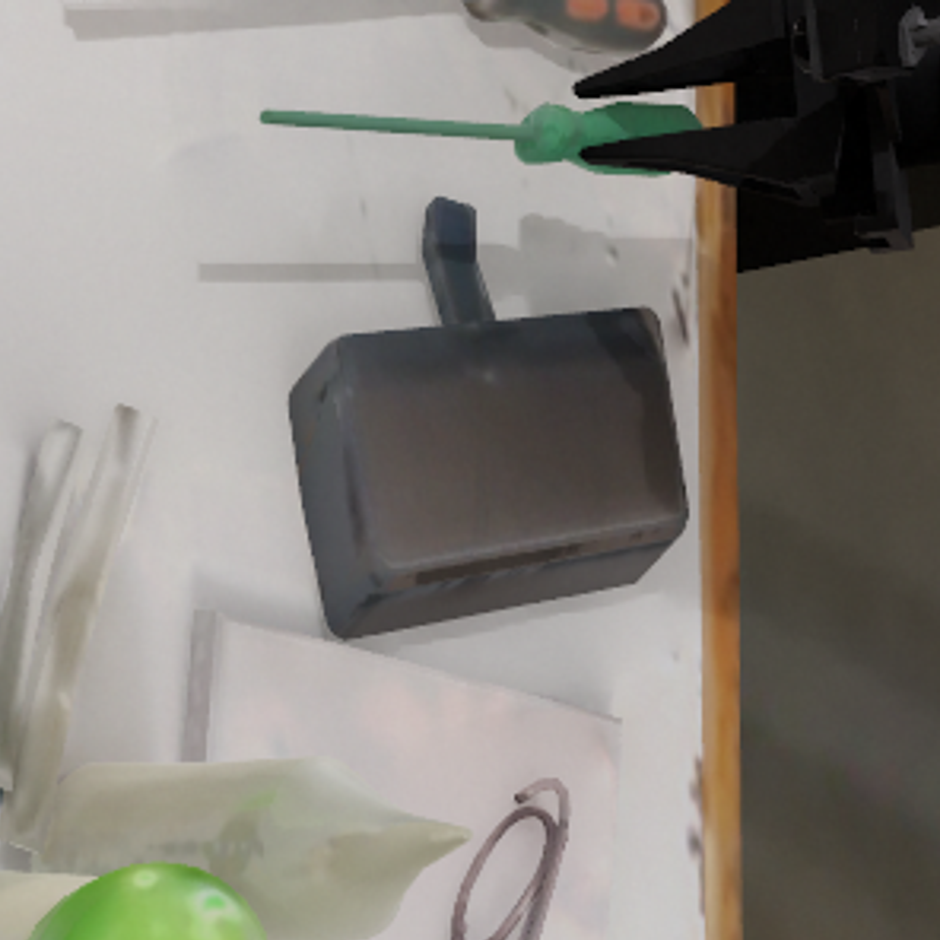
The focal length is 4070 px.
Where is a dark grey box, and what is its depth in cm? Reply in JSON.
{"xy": [582, 436], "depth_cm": 136.6}
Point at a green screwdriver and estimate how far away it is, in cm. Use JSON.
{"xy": [563, 134], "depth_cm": 130.8}
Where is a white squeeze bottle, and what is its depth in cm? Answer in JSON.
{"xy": [252, 817], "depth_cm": 113.8}
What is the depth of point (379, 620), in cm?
130.7
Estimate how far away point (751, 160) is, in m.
1.28
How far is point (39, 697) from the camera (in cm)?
121.0
